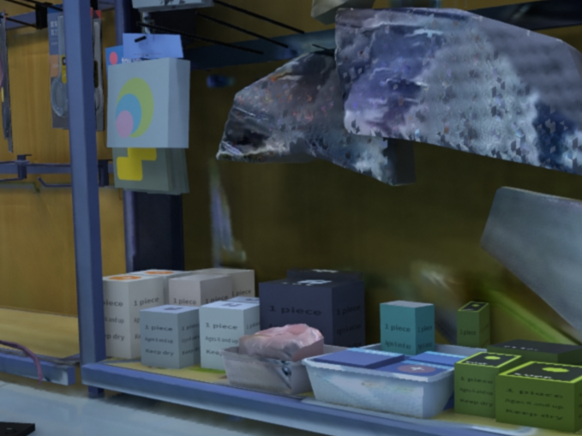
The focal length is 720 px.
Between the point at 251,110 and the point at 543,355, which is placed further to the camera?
the point at 251,110

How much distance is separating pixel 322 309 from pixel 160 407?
0.31 metres

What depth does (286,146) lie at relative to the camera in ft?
3.62

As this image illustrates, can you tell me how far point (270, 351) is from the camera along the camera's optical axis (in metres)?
1.06

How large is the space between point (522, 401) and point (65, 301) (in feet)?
3.67

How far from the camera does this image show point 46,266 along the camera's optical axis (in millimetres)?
1689

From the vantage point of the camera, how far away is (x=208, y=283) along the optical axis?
4.178 ft

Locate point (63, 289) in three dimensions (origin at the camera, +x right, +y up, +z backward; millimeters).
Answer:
(-524, -165, -1664)

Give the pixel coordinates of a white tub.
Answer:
(411, 397)

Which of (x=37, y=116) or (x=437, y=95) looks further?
(x=37, y=116)

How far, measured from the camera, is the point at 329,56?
111.0 centimetres

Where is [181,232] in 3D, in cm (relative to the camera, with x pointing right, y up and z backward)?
(-22.1, -2.9, -145.4)

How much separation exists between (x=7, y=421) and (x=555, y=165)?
89.1 centimetres

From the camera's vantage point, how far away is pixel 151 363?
1206mm

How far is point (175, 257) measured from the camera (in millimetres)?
1466

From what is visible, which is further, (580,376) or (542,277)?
(542,277)

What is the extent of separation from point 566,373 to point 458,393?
137 mm

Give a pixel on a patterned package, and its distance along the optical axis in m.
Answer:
(465, 72), 0.935 m

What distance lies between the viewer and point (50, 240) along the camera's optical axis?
1675 millimetres
